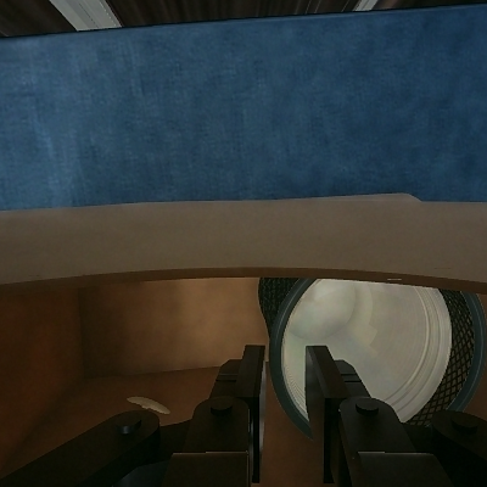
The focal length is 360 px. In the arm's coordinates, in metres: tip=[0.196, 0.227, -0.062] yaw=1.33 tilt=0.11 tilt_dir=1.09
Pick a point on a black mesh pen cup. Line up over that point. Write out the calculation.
Black mesh pen cup: pixel (476, 312)
Where the gripper would land: (279, 359)
Error right in the image ≈ 0.076 m
Error up in the image ≈ 0.016 m
Image right, in the arm's axes = (cos(yaw), sin(yaw)) = (cos(1.33), sin(1.33)) = (0.238, 0.971)
Image up, in the arm's axes = (-sin(yaw), cos(yaw)) = (-0.971, 0.238)
Move = error right × image right + error up × image up = 0.076 × (0.238, 0.971) + 0.016 × (-0.971, 0.238) = (0.003, 0.078) m
Target = tip + move = (0.196, 0.227) + (0.003, 0.078) = (0.199, 0.305) m
Length of the move = √(0.003² + 0.078²) = 0.078 m
Lined up already (within 0.02 m)? 0.078 ≥ 0.02, so no
